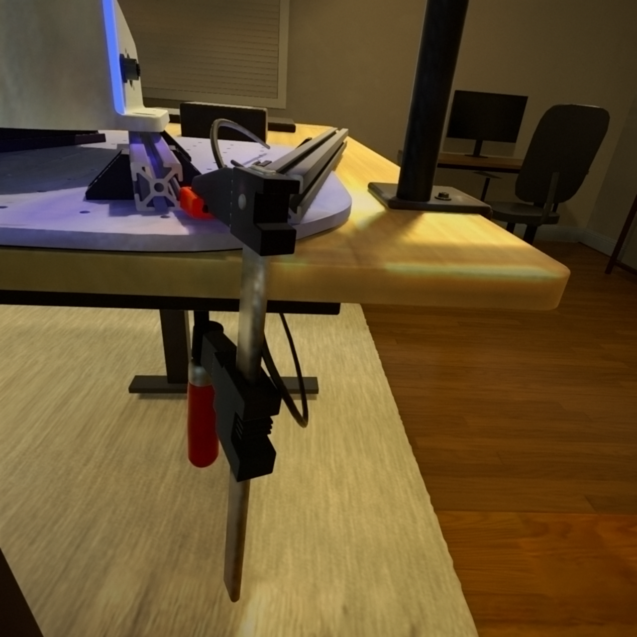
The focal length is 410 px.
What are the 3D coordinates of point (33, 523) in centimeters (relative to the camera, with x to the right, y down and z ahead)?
(-70.4, 50.7, 101.1)

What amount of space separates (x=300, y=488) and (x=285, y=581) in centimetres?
25.9

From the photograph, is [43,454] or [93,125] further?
[43,454]

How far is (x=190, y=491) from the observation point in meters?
1.128

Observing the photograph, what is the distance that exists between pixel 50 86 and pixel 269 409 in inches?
8.72

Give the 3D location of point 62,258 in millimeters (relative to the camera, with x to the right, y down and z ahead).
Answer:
(-119, -28, 191)

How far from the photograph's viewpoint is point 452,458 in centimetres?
133.3

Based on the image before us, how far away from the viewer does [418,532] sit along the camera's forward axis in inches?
42.16

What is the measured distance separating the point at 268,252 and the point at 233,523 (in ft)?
0.558

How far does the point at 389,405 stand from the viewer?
1533mm

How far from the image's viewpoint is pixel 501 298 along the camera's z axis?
0.716 ft

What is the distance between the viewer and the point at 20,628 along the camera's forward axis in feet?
1.599

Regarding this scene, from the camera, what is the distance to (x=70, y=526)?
101.1cm

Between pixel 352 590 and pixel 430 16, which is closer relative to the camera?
pixel 430 16

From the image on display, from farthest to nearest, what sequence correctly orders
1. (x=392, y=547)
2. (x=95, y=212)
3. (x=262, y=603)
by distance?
(x=392, y=547)
(x=262, y=603)
(x=95, y=212)

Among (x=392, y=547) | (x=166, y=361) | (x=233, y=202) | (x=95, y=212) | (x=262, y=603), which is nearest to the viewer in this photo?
(x=233, y=202)

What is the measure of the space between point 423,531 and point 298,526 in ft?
1.070

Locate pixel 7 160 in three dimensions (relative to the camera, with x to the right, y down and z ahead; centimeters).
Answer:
(-24.2, -12.3, 32.0)

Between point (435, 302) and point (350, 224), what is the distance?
0.289 feet

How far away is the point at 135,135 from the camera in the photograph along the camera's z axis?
12.63 inches

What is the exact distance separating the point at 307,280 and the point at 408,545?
1045 mm

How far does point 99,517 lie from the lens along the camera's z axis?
3.409 ft

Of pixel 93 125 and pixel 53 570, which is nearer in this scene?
pixel 93 125
